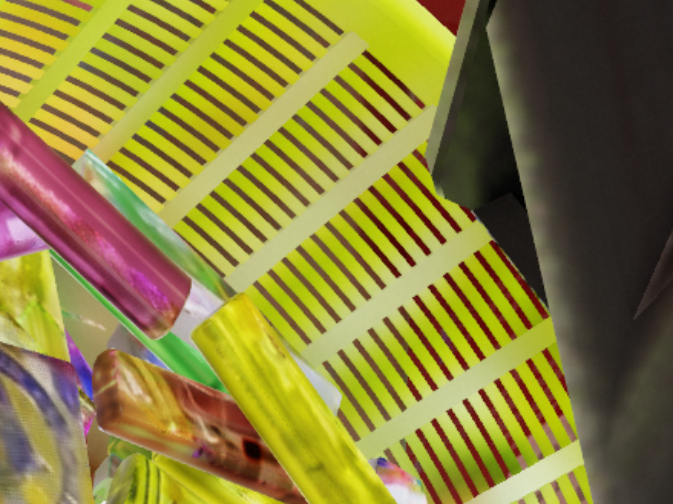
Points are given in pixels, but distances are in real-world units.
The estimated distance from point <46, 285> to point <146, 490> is 0.070 m.
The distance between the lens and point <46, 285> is 1.181 m.
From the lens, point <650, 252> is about 0.580 m away.
